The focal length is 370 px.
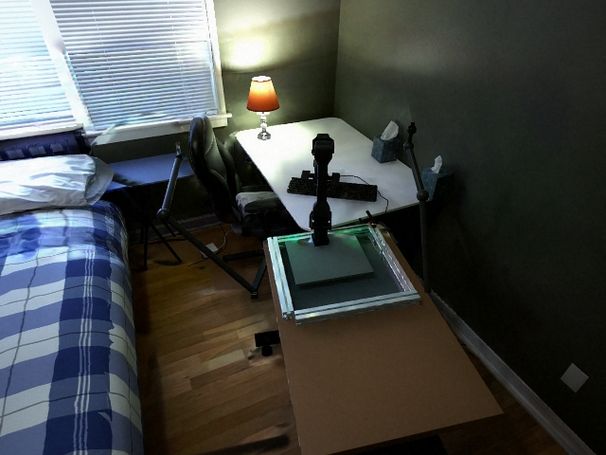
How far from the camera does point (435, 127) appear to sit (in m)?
1.88

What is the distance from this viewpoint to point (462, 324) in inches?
80.42

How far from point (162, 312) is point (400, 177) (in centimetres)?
159.0

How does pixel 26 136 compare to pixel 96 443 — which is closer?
pixel 96 443

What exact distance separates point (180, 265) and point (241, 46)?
147.2 cm

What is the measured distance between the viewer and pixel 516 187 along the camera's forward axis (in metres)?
1.54

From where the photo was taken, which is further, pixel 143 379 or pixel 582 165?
pixel 143 379

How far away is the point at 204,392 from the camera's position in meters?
1.82

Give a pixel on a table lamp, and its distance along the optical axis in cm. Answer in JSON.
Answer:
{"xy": [257, 101], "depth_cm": 222.2}

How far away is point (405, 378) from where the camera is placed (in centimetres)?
109.0

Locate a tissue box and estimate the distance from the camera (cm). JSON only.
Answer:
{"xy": [380, 151], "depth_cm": 212.9}

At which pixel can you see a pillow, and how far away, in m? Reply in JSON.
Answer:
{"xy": [61, 182], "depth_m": 1.940}

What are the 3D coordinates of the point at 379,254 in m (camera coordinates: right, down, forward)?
(0.315, 0.112, 1.531)

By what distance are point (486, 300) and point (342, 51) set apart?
178.9 cm

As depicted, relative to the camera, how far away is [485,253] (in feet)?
5.84

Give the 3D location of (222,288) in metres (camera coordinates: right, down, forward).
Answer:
(-0.519, 0.391, 2.371)

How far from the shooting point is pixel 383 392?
1.06 m

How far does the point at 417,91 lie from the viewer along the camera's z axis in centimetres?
192.8

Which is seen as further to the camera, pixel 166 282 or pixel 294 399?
pixel 166 282

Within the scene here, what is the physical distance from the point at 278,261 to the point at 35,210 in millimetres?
1411
